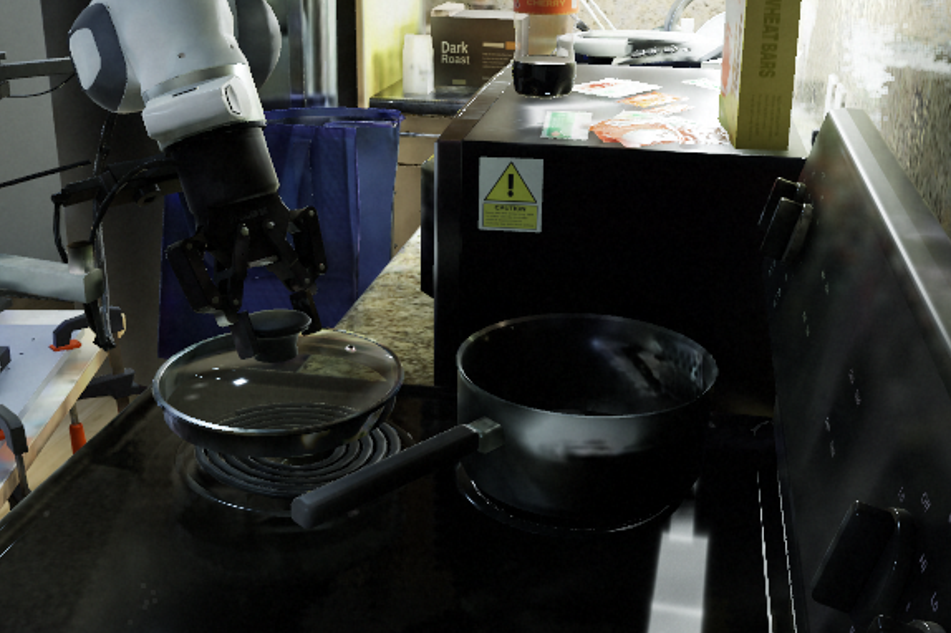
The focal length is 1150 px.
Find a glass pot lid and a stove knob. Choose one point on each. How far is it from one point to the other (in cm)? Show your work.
Glass pot lid: pixel (357, 396), depth ≈ 90.7 cm
Stove knob: pixel (880, 554), depth ≈ 42.7 cm
Offset across the image ≈ 24.0 cm
Depth offset = 90.7 − 42.7 = 48.0 cm
Distance = √(offset across the image² + depth offset²) = √(24.0² + 48.0²) = 53.7 cm
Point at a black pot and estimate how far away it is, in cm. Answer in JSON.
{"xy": [630, 433], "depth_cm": 81.8}
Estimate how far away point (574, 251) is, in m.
1.074
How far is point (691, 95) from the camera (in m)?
1.283
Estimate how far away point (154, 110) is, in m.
0.840
